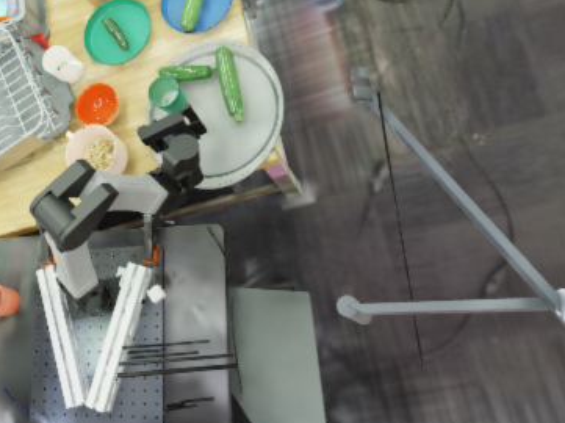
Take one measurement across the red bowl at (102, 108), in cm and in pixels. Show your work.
Physical size ≈ 10.0 cm
Edge pixels: (77, 104), (118, 104)
Size in pixels = 118 − 77 = 41 px
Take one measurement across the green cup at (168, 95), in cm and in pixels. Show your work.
Physical size ≈ 7.3 cm
Edge pixels: (158, 106), (179, 84)
Size in pixels = √((179 − 158)² + (106 − 84)²) = 30 px
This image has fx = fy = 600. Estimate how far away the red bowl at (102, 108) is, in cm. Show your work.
Depth = focal length × physical size ÷ size in pixels = 600 × 10.0 ÷ 41 = 146.3 cm
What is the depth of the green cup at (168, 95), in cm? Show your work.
Depth = focal length × physical size ÷ size in pixels = 600 × 7.3 ÷ 30 = 146.0 cm
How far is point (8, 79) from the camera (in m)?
1.57
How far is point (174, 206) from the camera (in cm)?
117.0
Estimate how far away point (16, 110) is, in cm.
150.6
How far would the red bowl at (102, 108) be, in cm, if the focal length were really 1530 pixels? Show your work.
Depth = focal length × physical size ÷ size in pixels = 1530 × 10.0 ÷ 41 = 373.2 cm
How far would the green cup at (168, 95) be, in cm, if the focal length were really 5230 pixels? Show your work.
Depth = focal length × physical size ÷ size in pixels = 5230 × 7.3 ÷ 30 = 1272.6 cm
